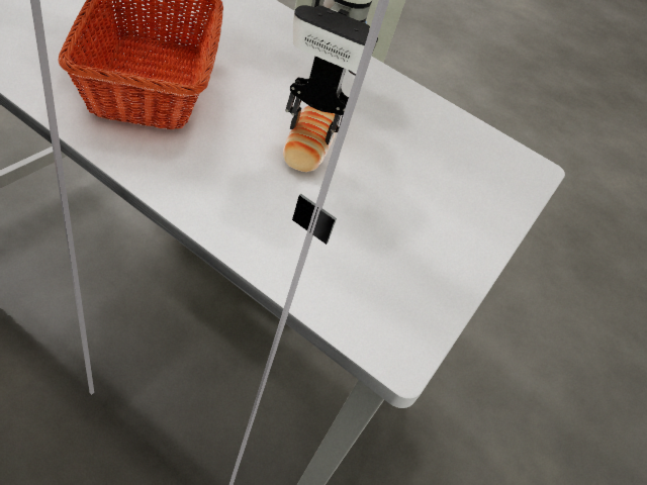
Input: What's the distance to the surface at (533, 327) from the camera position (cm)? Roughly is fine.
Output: Close to 174 cm.
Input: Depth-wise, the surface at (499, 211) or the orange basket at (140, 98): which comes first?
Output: the orange basket at (140, 98)
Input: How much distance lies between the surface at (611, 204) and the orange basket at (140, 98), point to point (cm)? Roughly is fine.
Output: ~208 cm
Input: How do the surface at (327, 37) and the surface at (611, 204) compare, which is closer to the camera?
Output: The surface at (327, 37) is closer to the camera.
